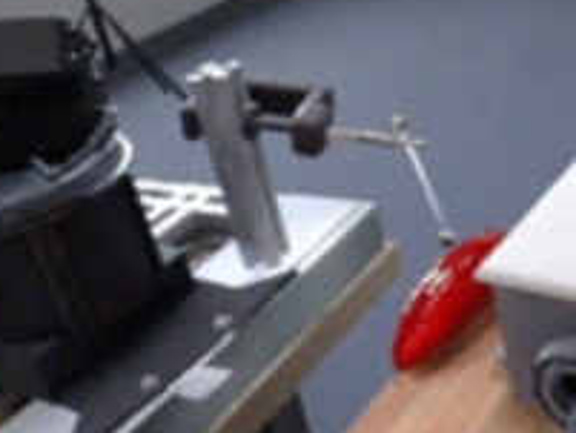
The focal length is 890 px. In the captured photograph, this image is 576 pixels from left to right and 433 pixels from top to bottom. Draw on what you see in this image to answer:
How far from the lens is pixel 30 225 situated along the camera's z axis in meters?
0.372

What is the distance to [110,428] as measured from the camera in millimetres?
371

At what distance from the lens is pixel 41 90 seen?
1.234 feet

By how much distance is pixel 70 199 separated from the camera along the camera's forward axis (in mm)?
380

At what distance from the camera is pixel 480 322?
399 millimetres

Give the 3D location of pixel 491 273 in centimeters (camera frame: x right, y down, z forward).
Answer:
(7.3, 2.0, 31.4)

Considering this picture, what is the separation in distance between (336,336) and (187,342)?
9.5 cm

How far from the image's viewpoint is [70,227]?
383 millimetres

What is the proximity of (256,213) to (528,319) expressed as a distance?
169 millimetres

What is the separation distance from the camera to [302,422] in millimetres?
626

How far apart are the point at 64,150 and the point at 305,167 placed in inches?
62.56

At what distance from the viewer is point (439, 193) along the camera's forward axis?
66.96 inches

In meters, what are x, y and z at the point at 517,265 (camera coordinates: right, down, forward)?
(0.083, 0.017, 0.313)

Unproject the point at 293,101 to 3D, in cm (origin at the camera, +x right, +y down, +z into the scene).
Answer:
(0.4, -5.8, 44.8)

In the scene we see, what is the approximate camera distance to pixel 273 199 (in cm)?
45.6
